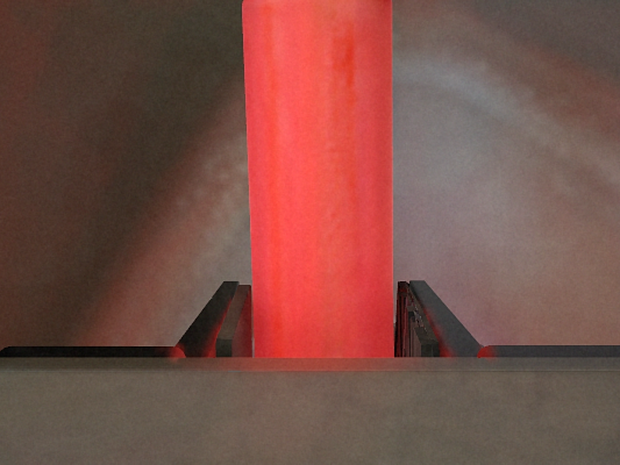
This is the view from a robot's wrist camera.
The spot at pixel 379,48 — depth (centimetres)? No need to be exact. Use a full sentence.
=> The estimated depth of the spot at pixel 379,48 from the camera is 17cm.
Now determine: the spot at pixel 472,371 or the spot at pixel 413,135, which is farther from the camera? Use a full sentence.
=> Of the spot at pixel 472,371 and the spot at pixel 413,135, the more distant from the viewpoint is the spot at pixel 413,135.
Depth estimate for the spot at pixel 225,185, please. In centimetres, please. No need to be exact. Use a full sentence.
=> The estimated depth of the spot at pixel 225,185 from the camera is 32cm.
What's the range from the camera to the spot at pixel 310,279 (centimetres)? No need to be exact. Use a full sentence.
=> In this image, the depth of the spot at pixel 310,279 is roughly 17cm.
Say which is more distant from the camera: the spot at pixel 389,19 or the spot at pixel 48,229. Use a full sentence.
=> Between the spot at pixel 48,229 and the spot at pixel 389,19, the one that lies farther from the camera is the spot at pixel 48,229.
